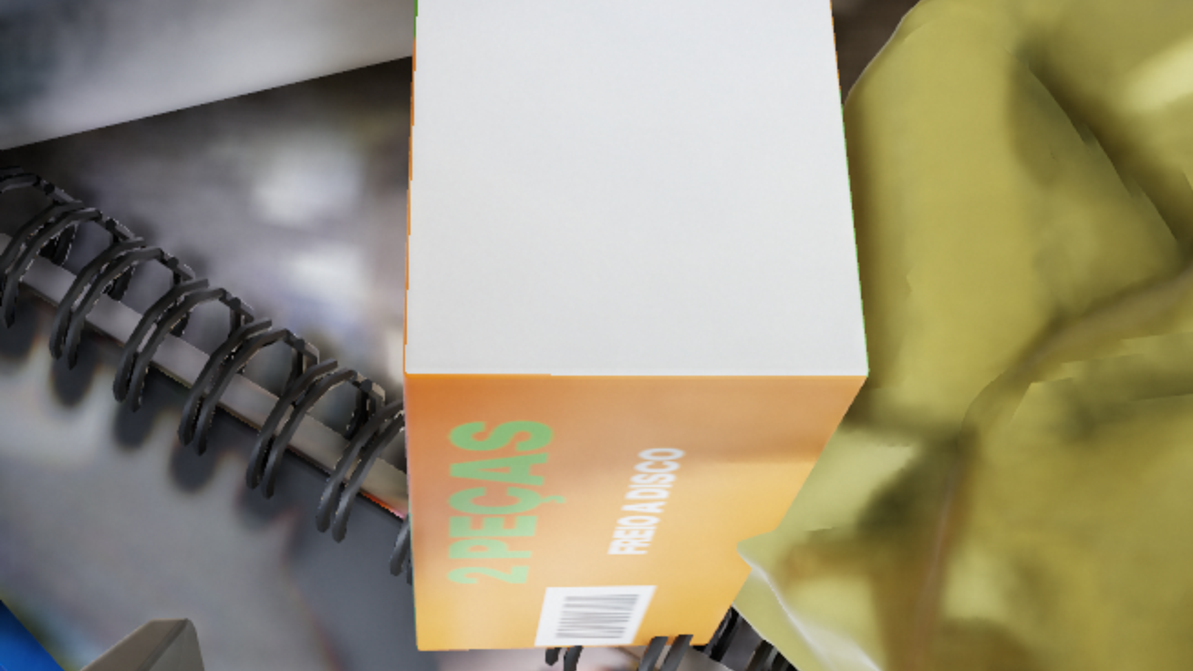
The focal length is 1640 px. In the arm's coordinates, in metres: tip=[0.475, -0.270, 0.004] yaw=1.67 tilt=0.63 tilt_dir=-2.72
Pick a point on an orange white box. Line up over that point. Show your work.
Orange white box: at (659, 190)
Going straight down, the gripper lands at: (850, 558)
Offset right in the picture ≈ -0.012 m
Offset up in the picture ≈ 0.038 m
Picture right, in the arm's axes = (cos(yaw), sin(yaw)) = (cos(1.67), sin(1.67)) = (-0.099, 0.995)
Picture up, in the arm's axes = (-sin(yaw), cos(yaw)) = (-0.995, -0.099)
Move = offset right × picture right + offset up × picture up = -0.012 × (-0.099, 0.995) + 0.038 × (-0.995, -0.099) = (-0.037, -0.016) m
Target = tip + move = (0.475, -0.270) + (-0.037, -0.016) = (0.438, -0.286) m
Length of the move = √((-0.037)² + (-0.016)²) = 0.040 m
Lined up to begin with (within 0.02 m)? 0.040 ≥ 0.02, so no
